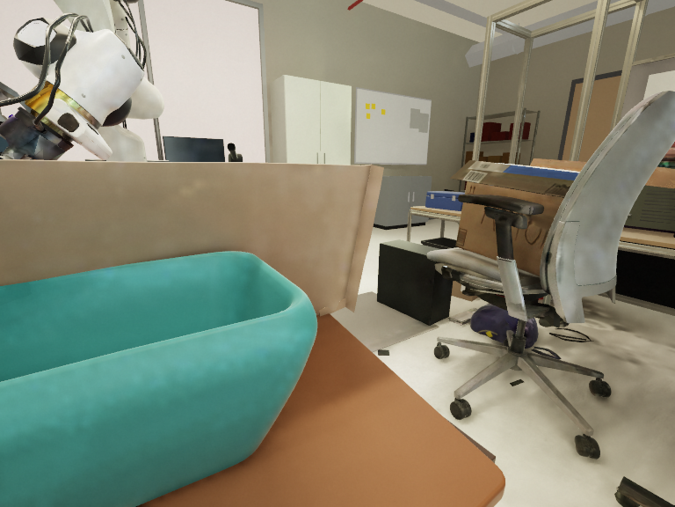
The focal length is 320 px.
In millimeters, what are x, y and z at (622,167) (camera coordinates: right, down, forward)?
(758, -228, 839)

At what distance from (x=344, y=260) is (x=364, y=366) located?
8.11 inches

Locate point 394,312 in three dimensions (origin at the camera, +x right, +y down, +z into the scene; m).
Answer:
(0.366, 0.383, 2.040)

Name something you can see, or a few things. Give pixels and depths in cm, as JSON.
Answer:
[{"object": "grey chair", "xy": [595, 227], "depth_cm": 91.5}]

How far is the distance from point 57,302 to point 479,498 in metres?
0.49

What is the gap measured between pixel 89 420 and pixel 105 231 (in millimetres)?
236

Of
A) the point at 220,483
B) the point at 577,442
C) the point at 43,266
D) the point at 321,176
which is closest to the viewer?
the point at 220,483

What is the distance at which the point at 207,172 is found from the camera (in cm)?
40.6

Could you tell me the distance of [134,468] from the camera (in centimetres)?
24.9

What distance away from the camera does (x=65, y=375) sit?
0.668ft

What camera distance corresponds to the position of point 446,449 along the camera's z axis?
0.34 m

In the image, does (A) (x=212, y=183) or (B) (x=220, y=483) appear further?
(A) (x=212, y=183)

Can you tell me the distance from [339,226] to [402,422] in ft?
1.05

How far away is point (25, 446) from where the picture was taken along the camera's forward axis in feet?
0.65

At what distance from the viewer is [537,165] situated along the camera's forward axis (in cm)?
140.3

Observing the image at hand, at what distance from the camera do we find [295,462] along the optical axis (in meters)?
0.32

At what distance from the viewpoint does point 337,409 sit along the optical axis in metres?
0.39

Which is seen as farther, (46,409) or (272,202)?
(272,202)
